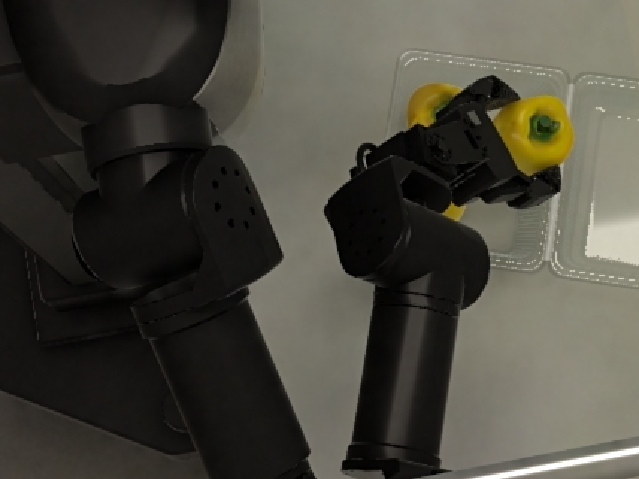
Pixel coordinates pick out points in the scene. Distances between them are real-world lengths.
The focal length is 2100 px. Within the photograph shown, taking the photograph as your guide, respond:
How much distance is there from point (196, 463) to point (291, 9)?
78.2 centimetres

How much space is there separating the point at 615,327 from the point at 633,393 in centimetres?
7.0

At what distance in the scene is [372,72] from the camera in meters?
2.25

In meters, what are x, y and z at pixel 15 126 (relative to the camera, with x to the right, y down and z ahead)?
(-0.264, -0.099, 1.832)

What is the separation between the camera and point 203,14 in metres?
1.65

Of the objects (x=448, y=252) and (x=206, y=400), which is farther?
(x=448, y=252)

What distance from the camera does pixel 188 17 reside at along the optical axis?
5.381ft

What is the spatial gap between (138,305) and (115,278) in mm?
29

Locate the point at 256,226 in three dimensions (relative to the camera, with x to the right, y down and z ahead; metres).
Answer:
(-0.050, -0.011, 1.646)

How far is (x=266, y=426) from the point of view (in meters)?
1.66

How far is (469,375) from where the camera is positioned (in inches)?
85.82

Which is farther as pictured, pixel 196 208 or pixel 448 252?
pixel 448 252

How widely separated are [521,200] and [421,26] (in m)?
0.34

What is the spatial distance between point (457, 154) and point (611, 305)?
0.41 m

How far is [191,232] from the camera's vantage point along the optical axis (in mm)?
1609

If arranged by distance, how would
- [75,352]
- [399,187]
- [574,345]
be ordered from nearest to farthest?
[399,187], [574,345], [75,352]

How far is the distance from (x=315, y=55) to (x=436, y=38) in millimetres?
132

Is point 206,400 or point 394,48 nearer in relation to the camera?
point 206,400

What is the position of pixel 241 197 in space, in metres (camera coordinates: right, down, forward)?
(-0.061, -0.033, 1.639)

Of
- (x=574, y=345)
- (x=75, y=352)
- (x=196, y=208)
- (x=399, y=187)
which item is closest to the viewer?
(x=196, y=208)

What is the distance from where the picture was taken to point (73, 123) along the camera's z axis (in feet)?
5.50

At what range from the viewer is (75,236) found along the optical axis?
166.9 centimetres

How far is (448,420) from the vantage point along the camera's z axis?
2.17 m
